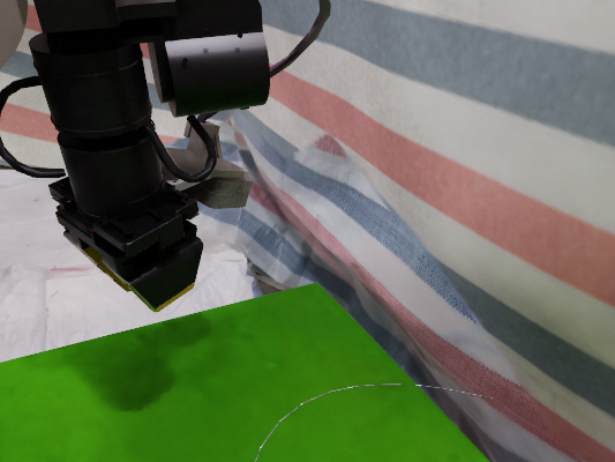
Prompt: Checking: how far is the spot at pixel column 204, row 407 from the spot at pixel column 436, row 449?
1) 11.1 cm
2) 24.2 cm
Response: 2

Prompt: The spot at pixel column 464, row 453 or the spot at pixel column 375, row 367, farther from camera?
1) the spot at pixel column 375, row 367
2) the spot at pixel column 464, row 453
Response: 1

Prompt: How far into the scene is the spot at pixel column 351, row 438, counting from the camera?
1) 102.8 cm
2) 51.1 cm
Response: 2

Prompt: Depth estimate for the spot at pixel column 436, row 449, please.
1) 116.7 cm
2) 51.7 cm
3) 77.7 cm
Response: 2

